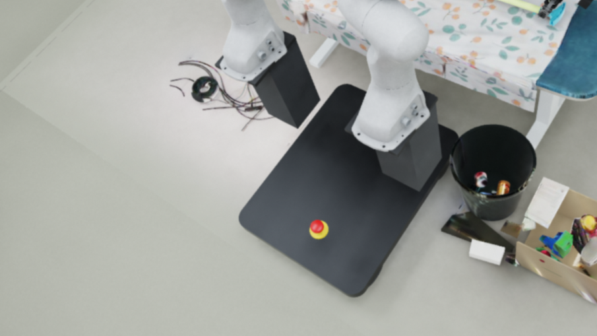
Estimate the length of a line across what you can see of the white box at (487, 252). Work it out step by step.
Real size ≈ 11.0 cm
Edge pixels: (470, 248), (502, 256)
Size in pixels = √((502 - 470)² + (256 - 248)²) = 33 px
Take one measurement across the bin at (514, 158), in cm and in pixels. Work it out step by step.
Real size ≈ 32.6 cm
Edge pixels: (468, 209), (510, 127)
Size in pixels = √((510 - 468)² + (209 - 127)²) = 92 px
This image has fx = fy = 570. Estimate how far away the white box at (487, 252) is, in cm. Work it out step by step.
Depth = focal length · real size / size in pixels = 570 · 11.0 / 33 = 190.0 cm
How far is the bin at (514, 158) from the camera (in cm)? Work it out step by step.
Depth = focal length · real size / size in pixels = 570 · 32.6 / 92 = 202.0 cm
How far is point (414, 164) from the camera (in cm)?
166.9
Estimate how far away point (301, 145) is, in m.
2.24
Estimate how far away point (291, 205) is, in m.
2.11
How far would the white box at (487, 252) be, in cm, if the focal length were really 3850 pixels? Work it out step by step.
Depth = focal length · real size / size in pixels = 3850 · 11.0 / 33 = 1283.3 cm
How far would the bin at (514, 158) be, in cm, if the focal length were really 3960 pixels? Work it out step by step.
Depth = focal length · real size / size in pixels = 3960 · 32.6 / 92 = 1403.2 cm
